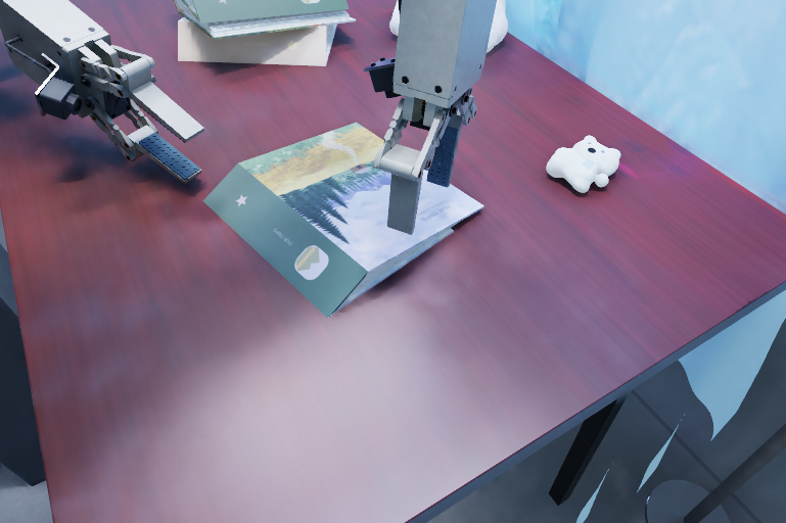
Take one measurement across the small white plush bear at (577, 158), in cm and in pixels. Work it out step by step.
Actual size: about 5.8 cm
Opposite edges: (559, 148), (608, 176)
Size in the image = sqrt((608 - 559)^2 + (176 - 148)^2) = 56 px
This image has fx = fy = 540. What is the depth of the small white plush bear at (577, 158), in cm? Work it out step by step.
Depth = focal length * actual size / size in the image = 540 * 5.8 / 56 = 55.9 cm
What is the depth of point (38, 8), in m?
0.447
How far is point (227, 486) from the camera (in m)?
0.331
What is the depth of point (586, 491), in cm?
107.5
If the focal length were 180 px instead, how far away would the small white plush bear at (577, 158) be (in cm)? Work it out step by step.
Depth = focal length * actual size / size in the image = 180 * 5.8 / 56 = 18.6 cm
